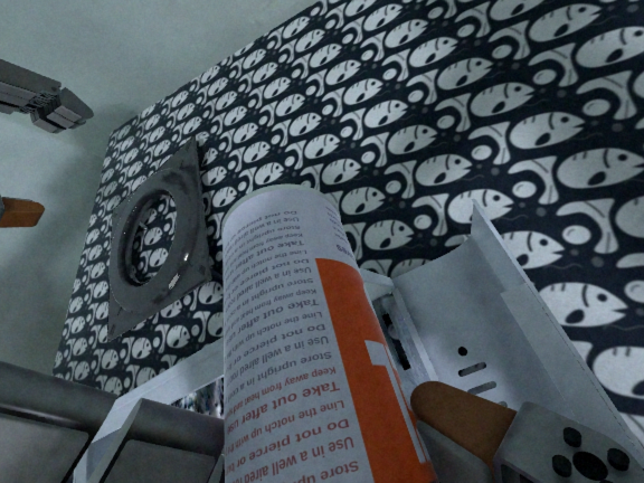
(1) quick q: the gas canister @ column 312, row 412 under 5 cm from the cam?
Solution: nope
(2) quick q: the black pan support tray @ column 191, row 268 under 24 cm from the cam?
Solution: nope
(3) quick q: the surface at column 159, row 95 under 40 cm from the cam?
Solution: nope
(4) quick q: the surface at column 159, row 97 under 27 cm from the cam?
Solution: nope
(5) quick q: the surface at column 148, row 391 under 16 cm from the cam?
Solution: nope
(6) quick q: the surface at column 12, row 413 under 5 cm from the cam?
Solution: nope
